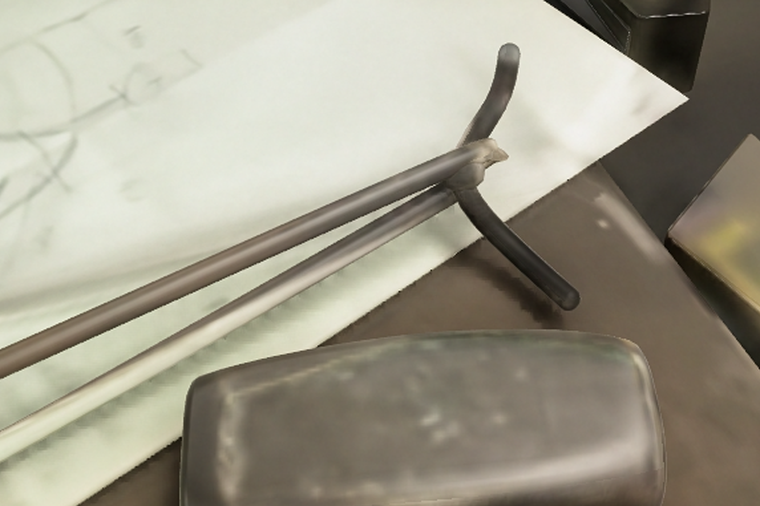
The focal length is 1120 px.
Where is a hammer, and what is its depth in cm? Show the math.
Location: (457, 417)
Edges: (181, 451), (665, 451)
Size in pixels = 665 - 181 = 484 px
Real size ≈ 9.9 cm
Depth = focal length · real size / size in pixels = 1120 · 9.9 / 484 = 22.9 cm
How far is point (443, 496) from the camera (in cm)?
22.2
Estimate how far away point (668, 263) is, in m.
0.309
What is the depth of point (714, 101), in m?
0.411
